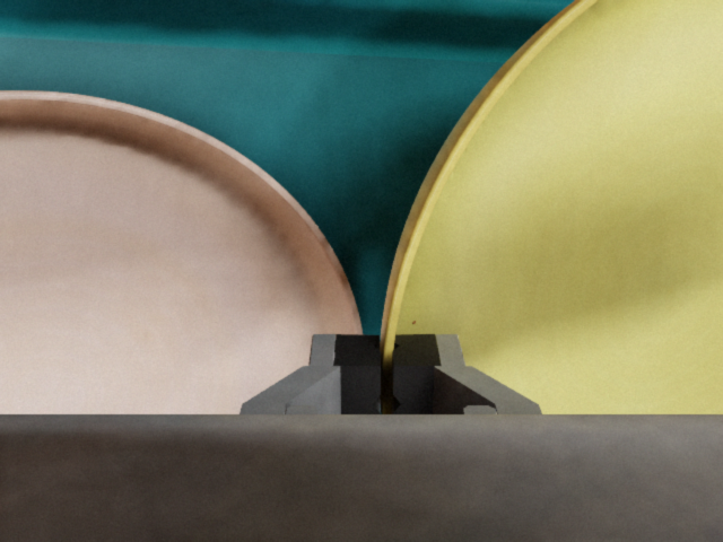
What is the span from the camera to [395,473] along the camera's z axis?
113mm

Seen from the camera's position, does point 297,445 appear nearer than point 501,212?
Yes

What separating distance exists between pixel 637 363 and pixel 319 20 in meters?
0.13

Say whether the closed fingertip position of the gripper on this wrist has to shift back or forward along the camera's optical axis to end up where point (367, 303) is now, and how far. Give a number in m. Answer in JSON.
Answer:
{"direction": "forward", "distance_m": 0.087}

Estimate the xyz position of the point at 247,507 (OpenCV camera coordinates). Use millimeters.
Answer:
(-15, 31, 107)

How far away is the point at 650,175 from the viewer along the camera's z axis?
20.2cm

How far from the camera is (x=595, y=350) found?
216 millimetres

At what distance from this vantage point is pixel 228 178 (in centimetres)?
22.9

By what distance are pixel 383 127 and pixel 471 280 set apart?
0.07m

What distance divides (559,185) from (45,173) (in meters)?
0.13

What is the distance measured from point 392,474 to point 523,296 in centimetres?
9.7

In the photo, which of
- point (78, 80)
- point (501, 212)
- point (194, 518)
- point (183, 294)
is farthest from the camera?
point (183, 294)

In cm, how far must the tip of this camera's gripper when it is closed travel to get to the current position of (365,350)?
1.6

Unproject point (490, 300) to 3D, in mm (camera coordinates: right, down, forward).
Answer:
(32, 7, 197)

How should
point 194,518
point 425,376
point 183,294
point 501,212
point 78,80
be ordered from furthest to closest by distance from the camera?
point 183,294, point 78,80, point 501,212, point 425,376, point 194,518

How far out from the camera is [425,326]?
0.19 meters

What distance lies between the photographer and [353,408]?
0.17 metres

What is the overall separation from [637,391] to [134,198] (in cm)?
15.1

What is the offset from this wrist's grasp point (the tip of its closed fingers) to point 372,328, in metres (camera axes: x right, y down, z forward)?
(-0.002, -0.001, 0.091)

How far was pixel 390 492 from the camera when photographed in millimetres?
109

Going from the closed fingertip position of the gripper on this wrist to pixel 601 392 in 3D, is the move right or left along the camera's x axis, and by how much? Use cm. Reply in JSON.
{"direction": "right", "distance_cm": 6.1}

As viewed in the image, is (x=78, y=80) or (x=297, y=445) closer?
(x=297, y=445)

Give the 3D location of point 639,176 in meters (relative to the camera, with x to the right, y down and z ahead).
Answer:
(0.069, -0.023, 0.201)

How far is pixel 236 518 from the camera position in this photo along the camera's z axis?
10.5cm

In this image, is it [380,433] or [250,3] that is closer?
[380,433]

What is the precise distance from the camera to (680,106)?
0.20m
